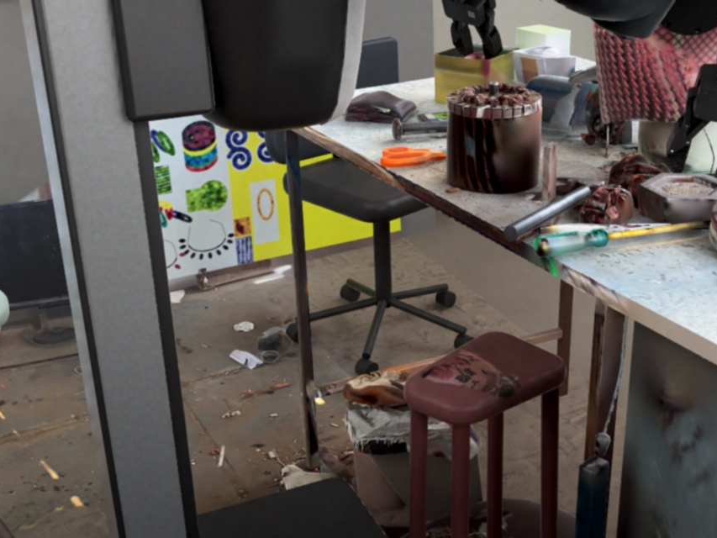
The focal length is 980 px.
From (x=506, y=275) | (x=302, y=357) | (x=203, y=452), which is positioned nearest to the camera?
(x=302, y=357)

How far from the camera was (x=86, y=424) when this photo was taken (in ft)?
7.94

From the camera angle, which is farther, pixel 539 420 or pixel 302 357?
pixel 539 420

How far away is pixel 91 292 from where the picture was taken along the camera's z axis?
40.44 inches

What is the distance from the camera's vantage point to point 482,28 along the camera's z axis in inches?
70.54

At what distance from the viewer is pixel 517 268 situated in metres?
3.17

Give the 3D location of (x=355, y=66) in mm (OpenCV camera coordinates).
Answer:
(-3, -211, 1024)

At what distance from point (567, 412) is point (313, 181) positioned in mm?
861

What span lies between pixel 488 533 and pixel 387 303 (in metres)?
1.06

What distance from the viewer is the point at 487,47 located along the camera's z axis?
181.2 centimetres

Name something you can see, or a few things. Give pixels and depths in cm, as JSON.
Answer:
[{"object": "dark red stool", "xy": [500, 370], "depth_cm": 148.1}, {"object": "metal hammer", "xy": [520, 228], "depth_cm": 118.2}, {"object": "motor core", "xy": [487, 151], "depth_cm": 134.6}, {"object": "brown leather wallet", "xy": [373, 106], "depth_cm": 174.8}, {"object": "motor stator", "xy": [491, 106], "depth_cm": 134.0}]

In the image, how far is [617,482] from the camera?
2101mm

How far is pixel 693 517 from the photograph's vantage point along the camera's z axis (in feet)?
3.45

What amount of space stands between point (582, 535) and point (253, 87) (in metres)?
0.64

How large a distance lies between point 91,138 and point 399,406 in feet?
3.63

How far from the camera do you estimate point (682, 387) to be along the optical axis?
40.50 inches

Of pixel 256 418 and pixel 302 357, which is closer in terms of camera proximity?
pixel 302 357

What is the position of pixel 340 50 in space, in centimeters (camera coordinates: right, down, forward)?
(-1.8, -22.0, 98.5)
